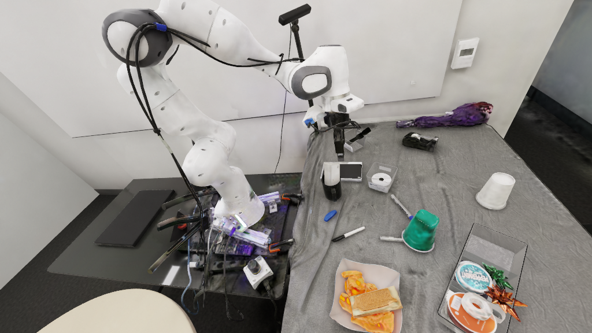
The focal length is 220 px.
What is the depth value of the white snack tray at pixel <387, 278>? No need to be exact. Tell me briefly.
=> Approximately 66 cm.
camera to the purple folded umbrella at pixel <481, 110> distance pls
No need to be exact. Tell me briefly.
=> 108 cm, roughly.
How far is the laptop computer at pixel <143, 205> from me, looking through this camera? No need to be exact. Answer in a sentence.
=> Its depth is about 119 cm.
From the white snack tray at pixel <387, 278>, how far is the purple folded umbrella at pixel <481, 110>? No need to be exact. Tell me briefly.
=> ~99 cm
The clear case at pixel <485, 244> closer than 30 cm to the lens? (Y/N)
=> N
What's the distance to the spot at <383, 205> from the camera position? No need to be exact. Answer in a sentence.
=> It's 89 cm away.
